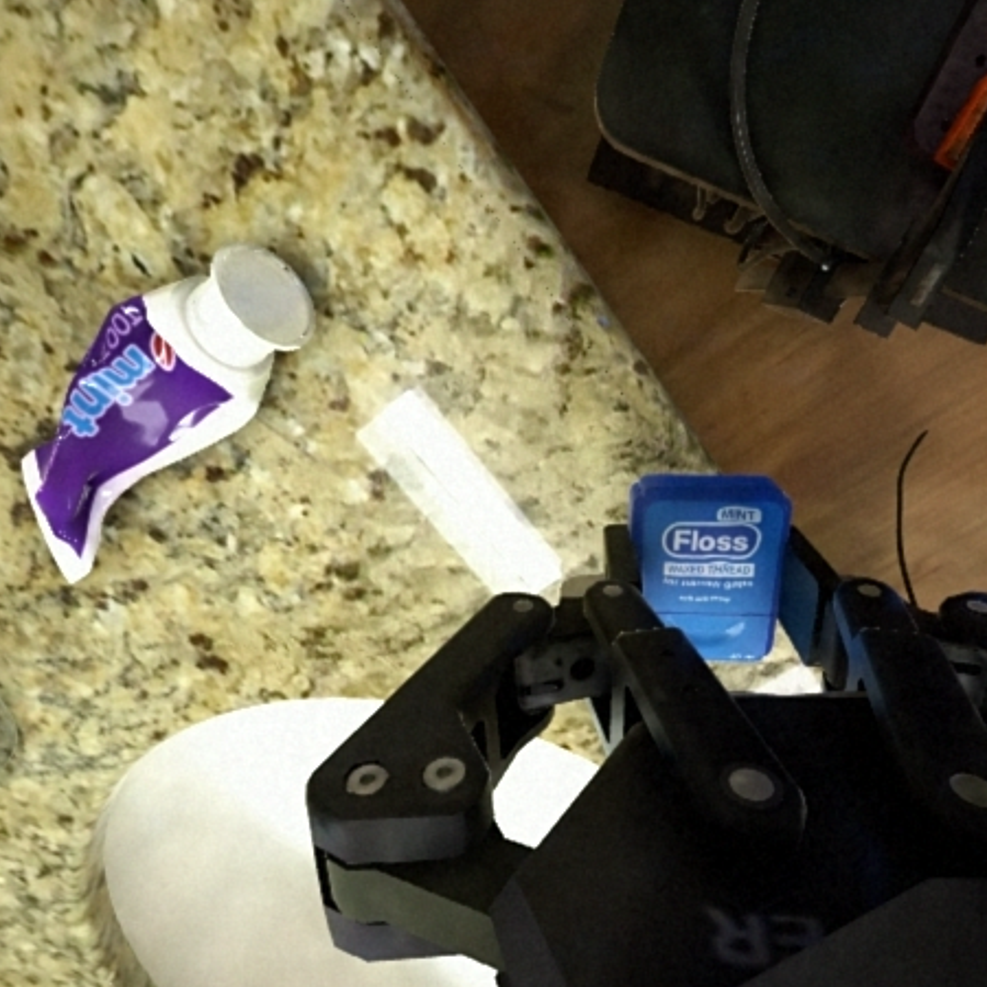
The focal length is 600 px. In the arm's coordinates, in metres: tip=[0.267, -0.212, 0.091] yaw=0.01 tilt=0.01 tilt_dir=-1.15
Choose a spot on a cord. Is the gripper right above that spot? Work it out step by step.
Cord: pixel (770, 209)
Going straight down, the gripper lands at: (670, 495)
Error right in the image ≈ 0.055 m
Error up in the image ≈ 0.102 m
Image right, in the arm's axes = (cos(yaw), sin(yaw)) = (cos(0.01), sin(0.01)) = (1.000, 0.010)
Image up, in the arm's axes = (-sin(yaw), cos(yaw)) = (-0.010, 1.000)
Move = error right × image right + error up × image up = 0.055 × (1.000, 0.010) + 0.102 × (-0.010, 1.000) = (0.054, 0.103) m
Goal = tip + move = (0.267, -0.212) + (0.054, 0.103) = (0.321, -0.109) m
Length of the move = √(0.054² + 0.103²) = 0.116 m
Lined up (within 0.02 m)? 0.116 ≥ 0.02, so no
